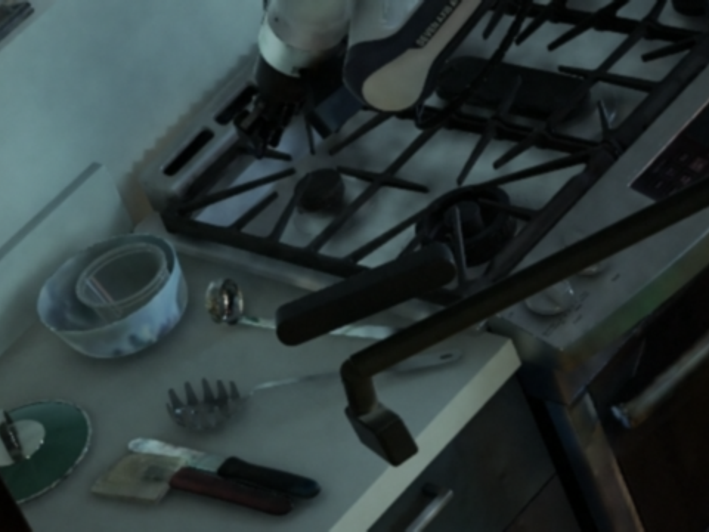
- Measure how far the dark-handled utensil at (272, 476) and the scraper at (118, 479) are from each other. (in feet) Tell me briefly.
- Roughly 0.7 feet.
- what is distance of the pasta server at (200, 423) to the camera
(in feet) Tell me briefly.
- Somewhere near 11.0 feet.
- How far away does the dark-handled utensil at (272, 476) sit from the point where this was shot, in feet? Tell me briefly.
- Approximately 10.5 feet.
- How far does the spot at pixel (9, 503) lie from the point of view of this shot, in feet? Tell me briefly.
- Close to 8.3 feet.
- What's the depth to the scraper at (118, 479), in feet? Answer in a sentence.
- The depth is 10.9 feet.
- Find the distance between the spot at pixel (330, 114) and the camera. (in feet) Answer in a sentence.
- The camera is 10.7 feet from the spot at pixel (330, 114).
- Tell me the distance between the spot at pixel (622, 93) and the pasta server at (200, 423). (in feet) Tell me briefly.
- Roughly 2.2 feet in a straight line.
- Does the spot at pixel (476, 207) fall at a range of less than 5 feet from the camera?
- No.
